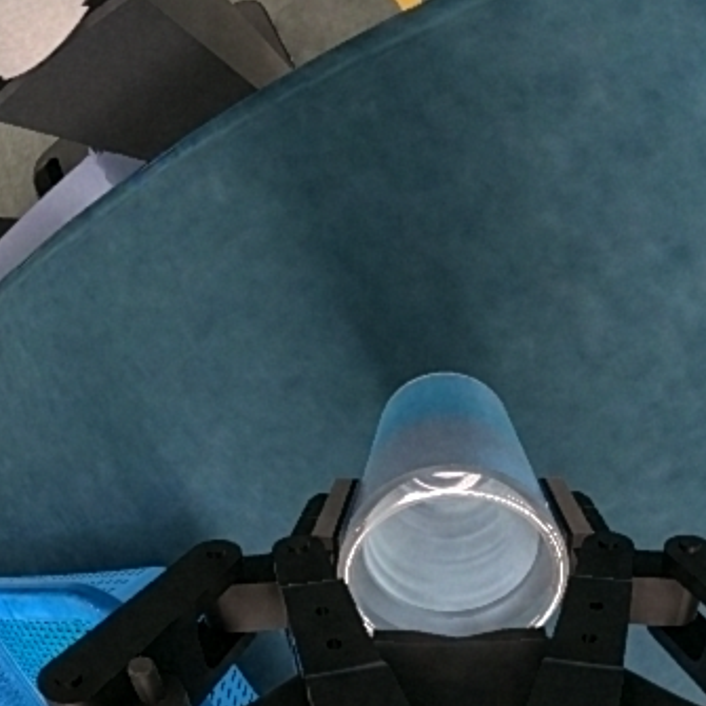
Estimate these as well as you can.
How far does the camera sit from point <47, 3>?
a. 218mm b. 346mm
a
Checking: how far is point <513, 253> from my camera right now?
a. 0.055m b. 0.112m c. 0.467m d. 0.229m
d
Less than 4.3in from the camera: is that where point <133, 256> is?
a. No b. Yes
a
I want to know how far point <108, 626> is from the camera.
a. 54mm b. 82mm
b
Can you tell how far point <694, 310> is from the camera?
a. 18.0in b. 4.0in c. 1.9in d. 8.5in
d
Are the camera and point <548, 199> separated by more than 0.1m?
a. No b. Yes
b
